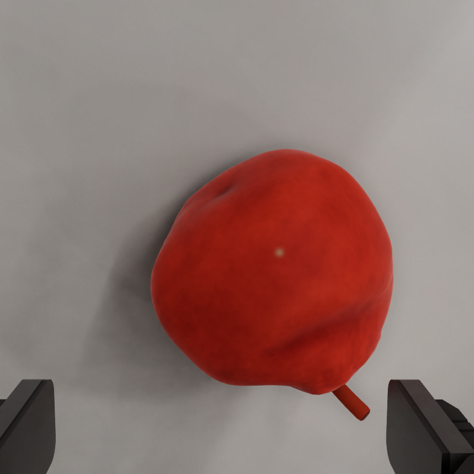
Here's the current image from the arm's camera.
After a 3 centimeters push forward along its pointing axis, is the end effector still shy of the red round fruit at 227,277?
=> nope
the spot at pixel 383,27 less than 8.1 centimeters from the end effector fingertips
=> nope
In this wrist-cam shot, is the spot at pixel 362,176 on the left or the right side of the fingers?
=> right
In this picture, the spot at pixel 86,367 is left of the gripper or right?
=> left
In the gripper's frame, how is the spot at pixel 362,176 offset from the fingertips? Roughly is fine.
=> right by 6 centimeters, up by 5 centimeters, forward by 9 centimeters
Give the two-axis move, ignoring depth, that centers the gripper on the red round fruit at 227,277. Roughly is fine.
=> right by 0 centimeters, up by 3 centimeters
